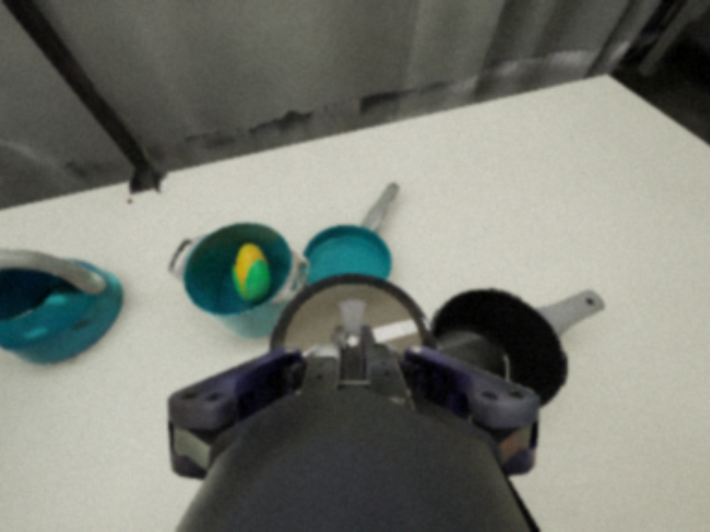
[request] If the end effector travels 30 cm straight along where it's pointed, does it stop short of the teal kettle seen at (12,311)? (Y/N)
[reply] N
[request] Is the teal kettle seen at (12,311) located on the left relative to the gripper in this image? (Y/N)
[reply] Y
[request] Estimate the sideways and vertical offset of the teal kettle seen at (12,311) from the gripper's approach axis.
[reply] 40.5 cm left, 2.2 cm down
